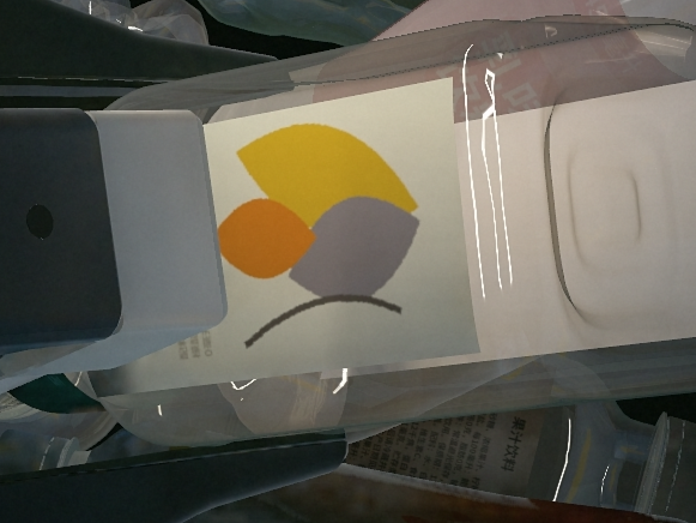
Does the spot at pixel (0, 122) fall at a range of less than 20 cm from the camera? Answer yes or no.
no
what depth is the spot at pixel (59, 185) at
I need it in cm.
roughly 44.2 cm
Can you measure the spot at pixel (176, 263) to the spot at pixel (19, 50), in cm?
roughly 8.4 cm
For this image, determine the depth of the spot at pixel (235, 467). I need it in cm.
roughly 54.8 cm
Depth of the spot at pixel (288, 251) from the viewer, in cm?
roughly 50.8 cm
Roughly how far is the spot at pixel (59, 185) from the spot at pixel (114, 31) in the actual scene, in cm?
roughly 10.5 cm
